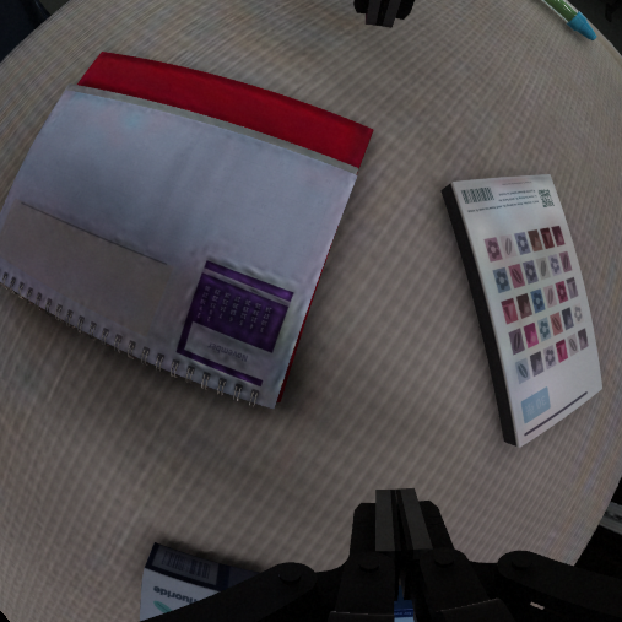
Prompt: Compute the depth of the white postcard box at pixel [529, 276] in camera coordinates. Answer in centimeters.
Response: 17.9 cm.

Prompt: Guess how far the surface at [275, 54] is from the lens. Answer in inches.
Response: Estimated at 7.3 in.

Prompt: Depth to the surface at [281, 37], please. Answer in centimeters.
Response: Roughly 18.8 cm.

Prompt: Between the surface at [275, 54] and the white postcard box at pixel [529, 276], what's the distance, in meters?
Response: That's roughly 0.226 m.

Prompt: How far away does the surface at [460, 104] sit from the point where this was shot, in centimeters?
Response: That's 20.3 cm.

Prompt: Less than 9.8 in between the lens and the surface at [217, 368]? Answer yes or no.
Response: yes

